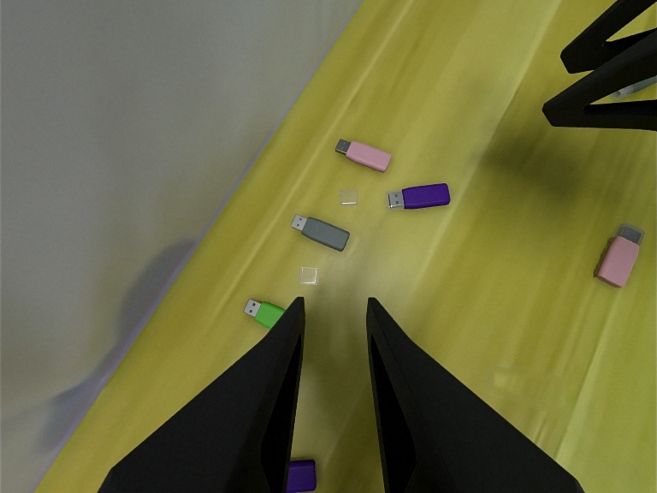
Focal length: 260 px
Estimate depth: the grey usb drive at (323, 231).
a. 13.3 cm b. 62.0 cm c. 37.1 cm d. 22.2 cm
d.

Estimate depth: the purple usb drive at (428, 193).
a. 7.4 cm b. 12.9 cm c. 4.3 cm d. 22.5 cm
d.

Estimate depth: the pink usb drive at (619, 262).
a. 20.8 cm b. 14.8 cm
a.

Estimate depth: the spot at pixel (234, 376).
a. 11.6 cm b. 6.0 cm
b.

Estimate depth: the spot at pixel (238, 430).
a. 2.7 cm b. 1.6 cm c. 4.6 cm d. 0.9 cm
c.

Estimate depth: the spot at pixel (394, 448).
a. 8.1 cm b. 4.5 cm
a.

